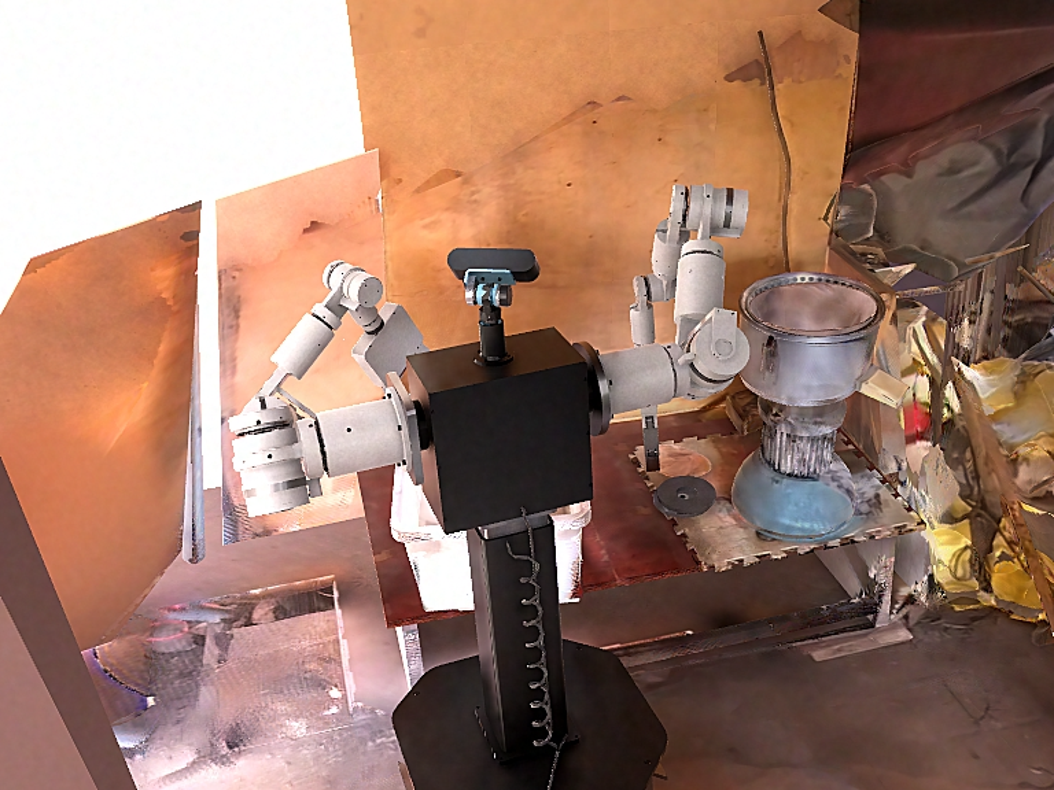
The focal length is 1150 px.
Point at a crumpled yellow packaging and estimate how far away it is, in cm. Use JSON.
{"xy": [1009, 591], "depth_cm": 302.8}
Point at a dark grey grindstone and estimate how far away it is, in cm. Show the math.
Location: (701, 501)
Endpoints: (657, 495), (716, 495)
Size in pixels = 716 − 657 = 59 px
Physical size ≈ 14.7 cm
Distance from the camera = focal length × physical size / size in pixels = 1150 × 14.7 / 59 = 286.5 cm
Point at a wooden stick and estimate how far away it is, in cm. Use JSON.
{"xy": [1027, 546], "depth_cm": 303.3}
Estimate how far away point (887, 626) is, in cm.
300.5
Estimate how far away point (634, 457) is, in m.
3.124
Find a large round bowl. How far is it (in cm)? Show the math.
Location: (789, 313)
Endpoints: (749, 309), (876, 309)
Size in pixels = 876 − 749 = 127 px
Physical size ≈ 28.3 cm
Distance from the camera = focal length × physical size / size in pixels = 1150 × 28.3 / 127 = 256.3 cm
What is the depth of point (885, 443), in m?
2.978
